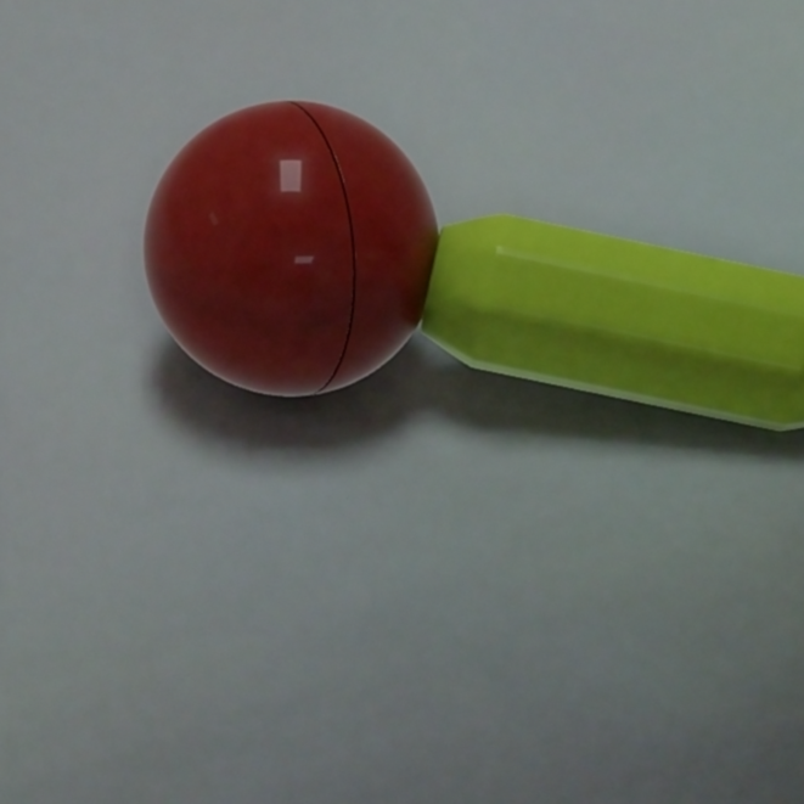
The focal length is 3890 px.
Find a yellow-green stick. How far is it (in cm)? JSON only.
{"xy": [568, 287], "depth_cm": 45.1}
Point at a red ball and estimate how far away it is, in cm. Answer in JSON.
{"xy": [274, 223], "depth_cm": 44.1}
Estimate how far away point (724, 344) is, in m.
0.451
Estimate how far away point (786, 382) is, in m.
0.452
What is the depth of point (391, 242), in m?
0.446
